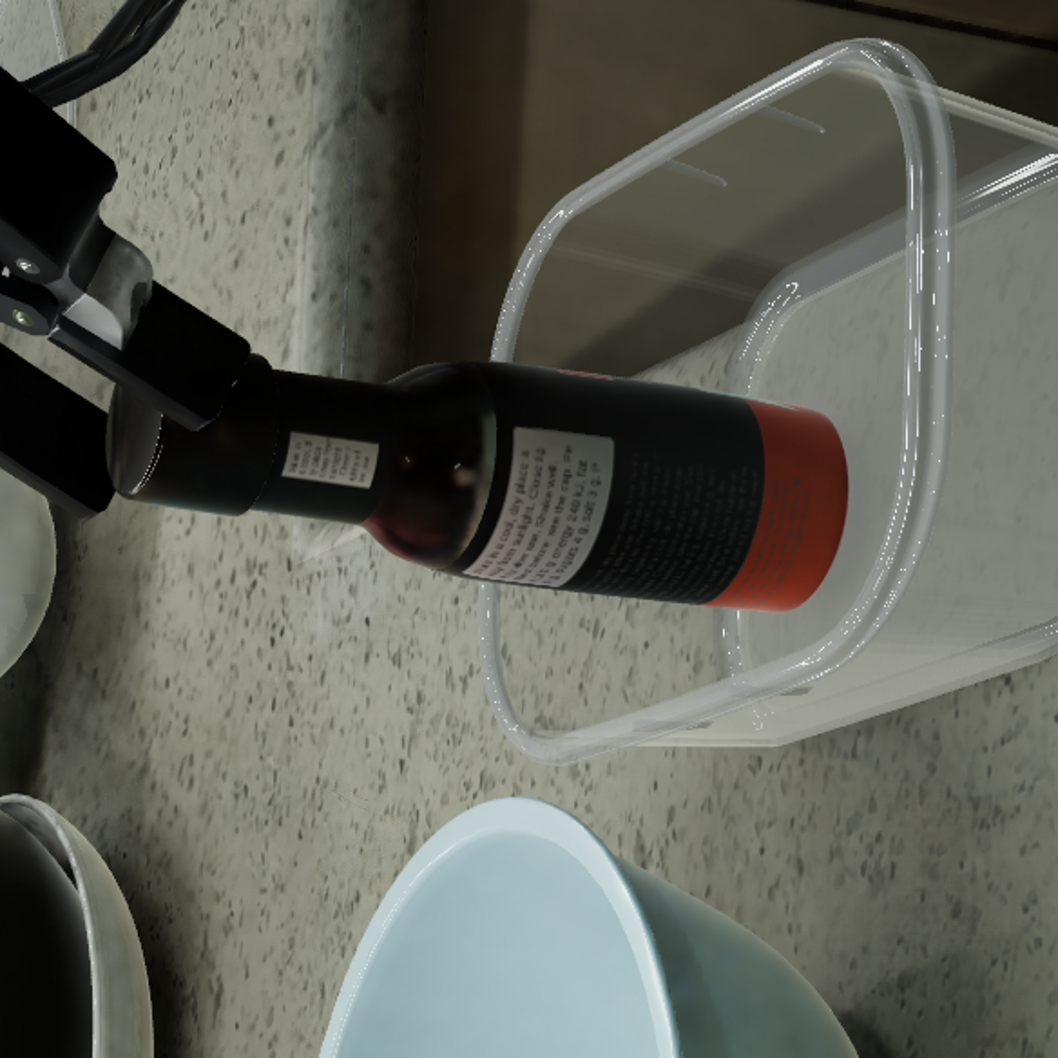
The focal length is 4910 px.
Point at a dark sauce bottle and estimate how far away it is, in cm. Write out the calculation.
Location: (435, 432)
Endpoints: (538, 588), (566, 369)
Apparent size = sqrt((566 - 538)**2 + (588 - 369)**2) = 221 px
True size ~ 4.7 cm
Depth = focal length * true size / apparent size = 4910 * 4.7 / 221 = 104.4 cm
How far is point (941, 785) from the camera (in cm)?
102.3
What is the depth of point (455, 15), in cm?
141.4
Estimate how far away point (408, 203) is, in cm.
136.8
